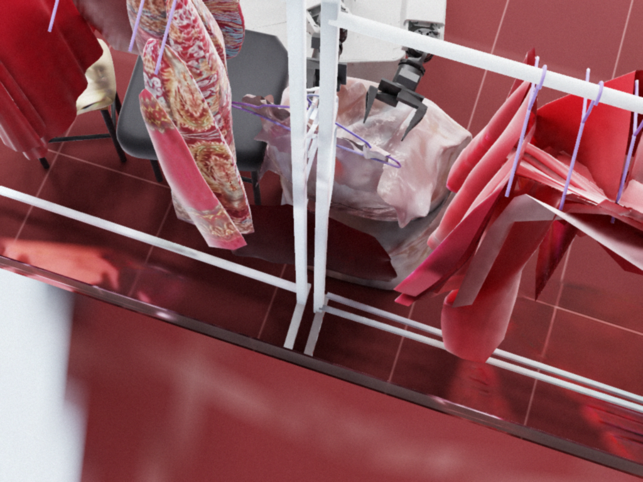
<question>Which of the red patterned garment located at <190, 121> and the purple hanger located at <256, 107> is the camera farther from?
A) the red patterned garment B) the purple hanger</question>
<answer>B</answer>
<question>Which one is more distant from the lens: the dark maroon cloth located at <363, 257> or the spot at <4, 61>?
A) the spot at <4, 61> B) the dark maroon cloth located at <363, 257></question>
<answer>B</answer>
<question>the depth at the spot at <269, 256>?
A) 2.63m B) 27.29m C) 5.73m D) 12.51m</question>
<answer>A</answer>
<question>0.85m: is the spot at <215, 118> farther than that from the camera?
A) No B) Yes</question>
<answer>B</answer>
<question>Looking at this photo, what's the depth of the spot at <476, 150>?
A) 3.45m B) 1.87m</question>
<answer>B</answer>
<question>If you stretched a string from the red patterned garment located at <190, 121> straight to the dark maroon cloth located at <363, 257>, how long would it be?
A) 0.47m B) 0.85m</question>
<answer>B</answer>
